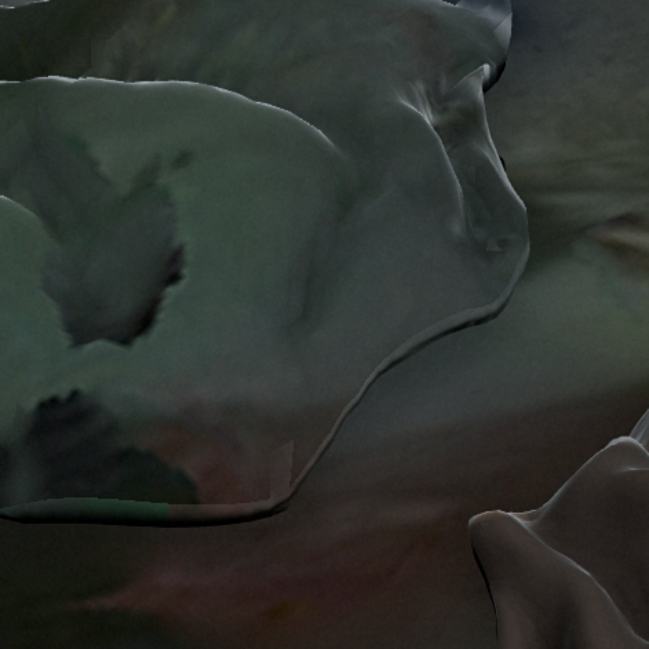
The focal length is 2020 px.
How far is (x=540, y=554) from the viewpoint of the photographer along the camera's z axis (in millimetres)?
513

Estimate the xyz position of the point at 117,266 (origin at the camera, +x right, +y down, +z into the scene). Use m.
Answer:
(-0.061, -0.017, 0.595)

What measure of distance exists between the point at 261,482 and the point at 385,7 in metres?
0.22

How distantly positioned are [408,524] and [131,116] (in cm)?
15.6

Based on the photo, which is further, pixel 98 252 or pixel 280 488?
pixel 98 252

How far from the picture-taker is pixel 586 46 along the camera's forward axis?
2.498 feet

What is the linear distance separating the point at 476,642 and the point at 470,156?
18.8cm

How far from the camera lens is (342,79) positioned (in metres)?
0.67

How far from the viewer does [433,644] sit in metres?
0.53

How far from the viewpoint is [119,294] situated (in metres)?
0.59

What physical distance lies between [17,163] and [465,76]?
0.17m

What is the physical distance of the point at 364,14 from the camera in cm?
69.2

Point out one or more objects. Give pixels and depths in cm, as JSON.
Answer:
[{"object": "crumpled sack", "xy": [29, 157], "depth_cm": 63.0}]

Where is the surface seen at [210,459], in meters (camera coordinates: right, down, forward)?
(-0.031, 0.036, 0.549)

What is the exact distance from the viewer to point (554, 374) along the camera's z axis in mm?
613

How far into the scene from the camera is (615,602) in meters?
0.50
